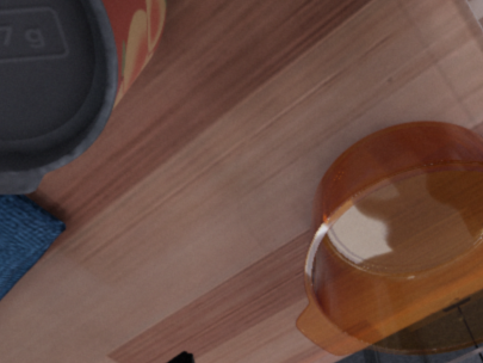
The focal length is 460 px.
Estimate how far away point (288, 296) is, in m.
0.215
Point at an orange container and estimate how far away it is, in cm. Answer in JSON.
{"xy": [472, 263], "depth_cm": 19.4}
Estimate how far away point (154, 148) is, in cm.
17.1
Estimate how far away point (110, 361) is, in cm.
23.9
